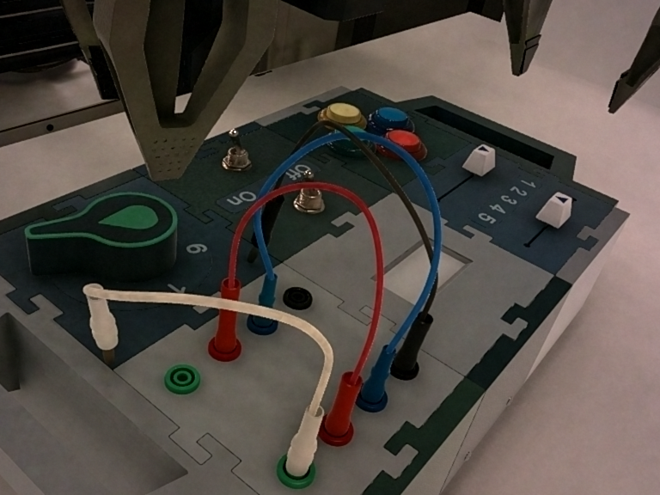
Query: Please give distance of the black plug at pixel (404, 361) from the white plug at pixel (307, 444). No need to be exact. Reply in plain English.
Result: It's about 3 in.
Query: Please give distance of the red plug at pixel (334, 420) from pixel (13, 386). No need to be exact. Reply in plain English.
Result: It's about 6 in.
Query: Please give distance of pixel (238, 188) from pixel (454, 219). No need to be exact. Reply in plain English.
Result: It's about 5 in.
Query: Please give distance of pixel (147, 459) from pixel (100, 36). No need to be exact. Reply in plain English.
Result: It's about 6 in.
Query: Please give distance of pixel (32, 421) from pixel (170, 430). No need to be exact. Reply in plain English.
Result: It's about 2 in.
Query: Estimate the distance between the camera and pixel (454, 219). No need to be exact. Reply in plain English.
Result: Estimated at 15 in.
Query: Camera distance of the red plug at pixel (334, 420)? No need to be exact. Reply in plain English.
Result: The camera is 9 in from the red plug at pixel (334, 420).
Query: What's the depth of the white plug at pixel (307, 444) in this frame? No need to be exact. Reply in plain English.
Result: Approximately 8 in.
